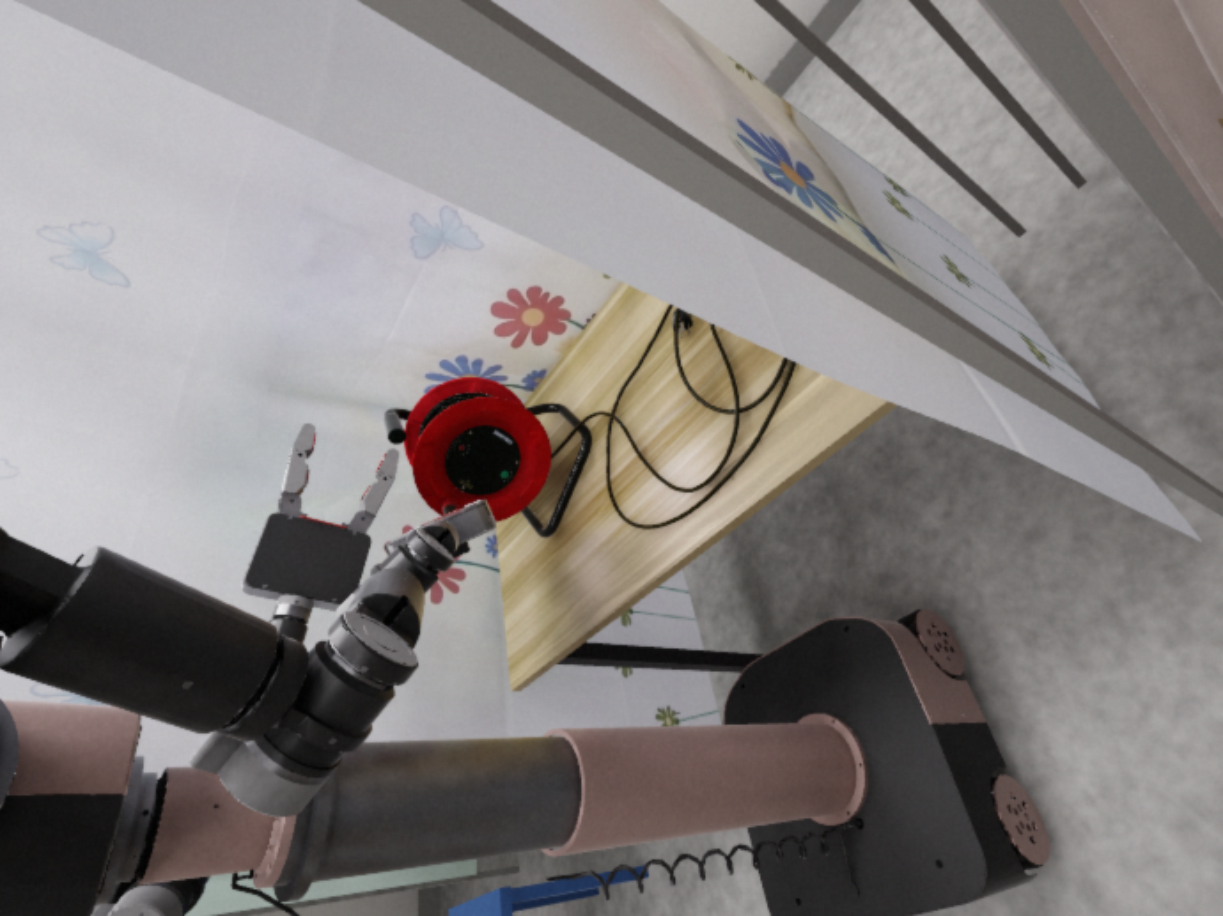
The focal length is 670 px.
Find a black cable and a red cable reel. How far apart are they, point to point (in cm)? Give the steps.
Black cable: at (683, 319), depth ≈ 108.6 cm
Red cable reel: at (458, 452), depth ≈ 117.4 cm
Difference across the image ≈ 44.8 cm
Depth difference = 117.4 - 108.6 = 8.8 cm
Total distance = √(difference across the image² + depth difference²) = √(44.8² + 8.8²) = 45.7 cm
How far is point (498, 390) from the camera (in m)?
1.309
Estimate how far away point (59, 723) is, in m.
0.570
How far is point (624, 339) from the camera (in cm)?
126.2
